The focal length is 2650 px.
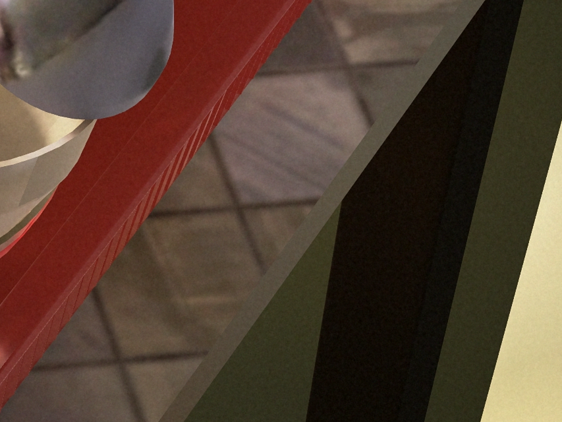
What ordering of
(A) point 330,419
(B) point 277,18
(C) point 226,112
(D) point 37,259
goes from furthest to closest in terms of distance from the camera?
1. (A) point 330,419
2. (C) point 226,112
3. (B) point 277,18
4. (D) point 37,259

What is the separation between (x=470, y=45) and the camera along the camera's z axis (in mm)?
1322

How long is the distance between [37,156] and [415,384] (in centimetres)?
87.5

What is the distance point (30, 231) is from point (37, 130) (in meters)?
0.190

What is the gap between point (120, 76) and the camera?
781mm

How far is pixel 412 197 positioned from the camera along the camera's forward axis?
144.2 centimetres

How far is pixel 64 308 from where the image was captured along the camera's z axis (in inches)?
38.50

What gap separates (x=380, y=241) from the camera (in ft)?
4.885

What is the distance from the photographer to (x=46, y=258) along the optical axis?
0.924 metres

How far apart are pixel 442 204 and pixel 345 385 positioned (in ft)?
0.734

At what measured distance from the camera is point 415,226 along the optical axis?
4.792ft

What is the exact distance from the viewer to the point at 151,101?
1.072 m

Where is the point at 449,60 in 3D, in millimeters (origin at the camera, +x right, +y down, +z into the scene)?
(85, -76, 1340)

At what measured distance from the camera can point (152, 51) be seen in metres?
0.786

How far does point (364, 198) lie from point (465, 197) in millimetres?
58

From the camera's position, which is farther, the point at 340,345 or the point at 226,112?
the point at 340,345

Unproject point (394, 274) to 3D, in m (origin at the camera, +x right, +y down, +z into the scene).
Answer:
(0.065, 0.036, 1.506)

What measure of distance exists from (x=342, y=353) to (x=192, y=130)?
2.103 feet

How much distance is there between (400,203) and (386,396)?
0.633ft

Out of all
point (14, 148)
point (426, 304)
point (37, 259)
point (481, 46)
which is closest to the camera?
point (14, 148)

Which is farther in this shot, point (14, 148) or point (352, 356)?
point (352, 356)

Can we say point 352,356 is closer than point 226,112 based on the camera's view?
No

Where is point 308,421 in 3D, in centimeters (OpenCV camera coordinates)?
(1.8, 13.3, 167.7)
